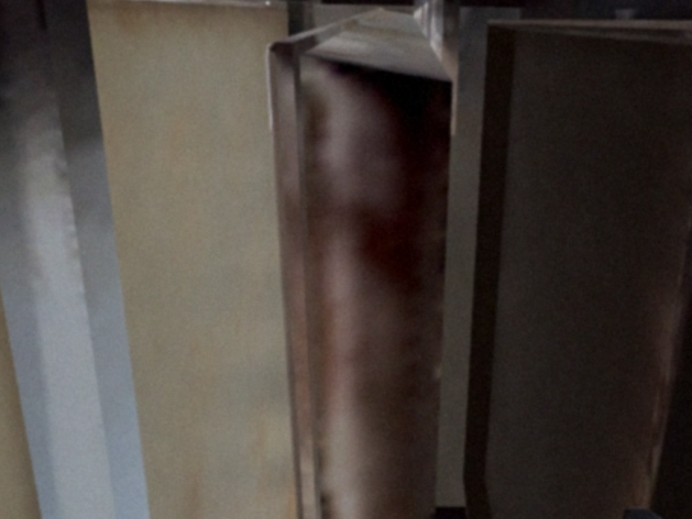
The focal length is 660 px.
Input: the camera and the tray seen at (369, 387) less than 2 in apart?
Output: no
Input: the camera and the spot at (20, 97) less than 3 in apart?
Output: no
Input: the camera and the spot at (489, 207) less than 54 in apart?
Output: yes
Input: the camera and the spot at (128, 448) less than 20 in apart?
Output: yes
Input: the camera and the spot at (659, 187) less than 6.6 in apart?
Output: no
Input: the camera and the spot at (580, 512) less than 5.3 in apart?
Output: no
